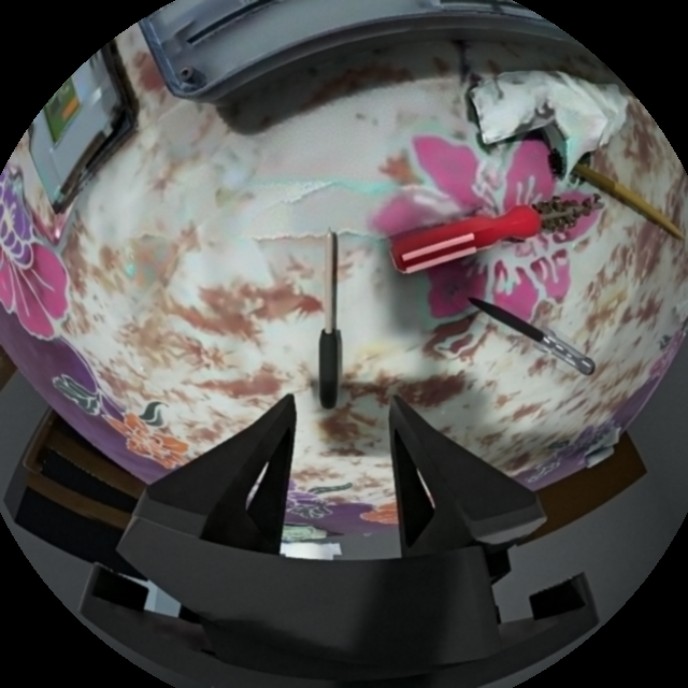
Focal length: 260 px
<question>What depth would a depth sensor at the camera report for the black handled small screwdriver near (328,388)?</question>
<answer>125 millimetres</answer>
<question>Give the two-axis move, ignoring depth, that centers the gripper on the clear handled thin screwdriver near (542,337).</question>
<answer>right 101 millimetres, then up 29 millimetres</answer>
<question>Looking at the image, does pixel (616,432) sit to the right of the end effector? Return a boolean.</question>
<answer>true</answer>
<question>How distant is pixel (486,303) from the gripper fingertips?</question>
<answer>76 millimetres</answer>
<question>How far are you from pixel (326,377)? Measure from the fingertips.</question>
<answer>15 millimetres</answer>
